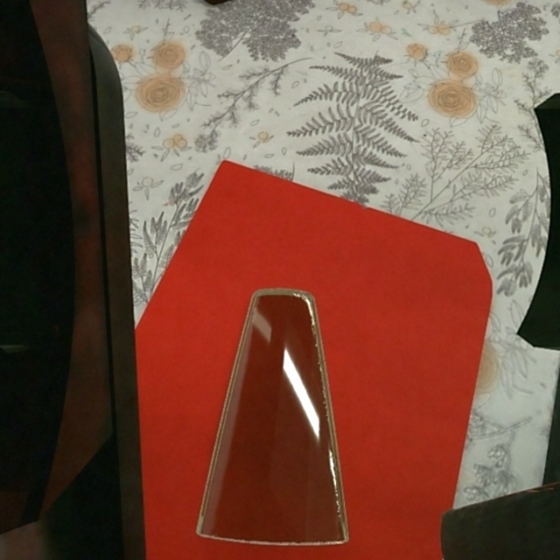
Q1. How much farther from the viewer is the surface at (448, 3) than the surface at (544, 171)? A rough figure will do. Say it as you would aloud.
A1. seven centimetres

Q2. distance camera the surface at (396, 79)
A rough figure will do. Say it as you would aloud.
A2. thirty-four centimetres

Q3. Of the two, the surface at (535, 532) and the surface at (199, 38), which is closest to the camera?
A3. the surface at (535, 532)

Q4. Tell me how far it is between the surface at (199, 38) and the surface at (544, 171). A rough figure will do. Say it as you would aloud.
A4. thirty centimetres

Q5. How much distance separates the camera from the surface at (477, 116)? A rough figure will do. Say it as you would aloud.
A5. thirty-two centimetres

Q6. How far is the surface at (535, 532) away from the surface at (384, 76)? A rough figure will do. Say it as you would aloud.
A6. thirty-five centimetres

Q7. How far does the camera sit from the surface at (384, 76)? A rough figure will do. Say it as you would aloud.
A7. thirty-four centimetres

